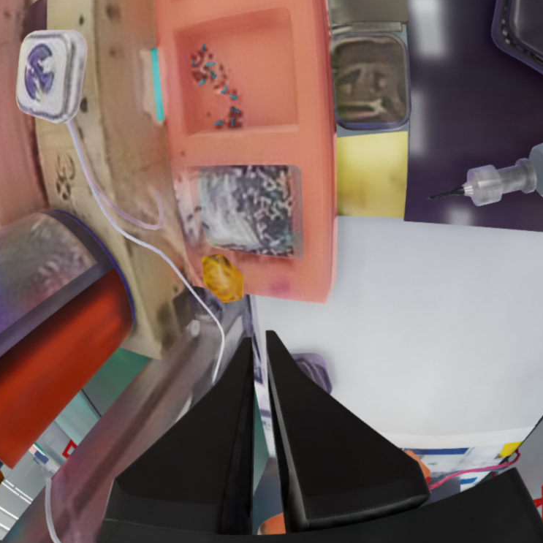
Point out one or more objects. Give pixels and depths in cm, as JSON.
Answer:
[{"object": "tool holder", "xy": [51, 291], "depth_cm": 10.7}, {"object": "rounded square container", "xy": [357, 93], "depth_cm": 12.8}, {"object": "amber hexagon", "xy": [221, 268], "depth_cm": 16.9}, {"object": "dark grey cover", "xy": [530, 10], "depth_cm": 6.4}]

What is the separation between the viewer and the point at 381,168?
14.5 cm

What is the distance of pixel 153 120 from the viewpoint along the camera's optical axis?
139mm

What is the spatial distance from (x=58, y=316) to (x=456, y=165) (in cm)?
20.0

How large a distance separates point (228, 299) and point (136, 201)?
7.7cm

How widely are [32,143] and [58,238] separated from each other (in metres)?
0.060

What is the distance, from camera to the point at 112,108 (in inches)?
4.41

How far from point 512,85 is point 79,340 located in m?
0.241

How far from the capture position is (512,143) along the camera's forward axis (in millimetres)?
116

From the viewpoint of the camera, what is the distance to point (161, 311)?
174 millimetres

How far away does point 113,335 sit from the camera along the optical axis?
142 mm

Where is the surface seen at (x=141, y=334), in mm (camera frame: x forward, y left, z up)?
(170, 77, -39)

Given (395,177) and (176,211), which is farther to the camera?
(176,211)

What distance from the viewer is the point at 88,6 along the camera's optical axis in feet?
0.260

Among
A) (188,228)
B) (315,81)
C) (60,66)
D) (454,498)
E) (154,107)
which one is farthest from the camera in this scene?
(188,228)

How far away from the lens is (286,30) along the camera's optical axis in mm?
115

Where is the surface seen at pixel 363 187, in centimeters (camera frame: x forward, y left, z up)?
(15.2, -4.9, 4.3)

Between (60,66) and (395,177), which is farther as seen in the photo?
(395,177)
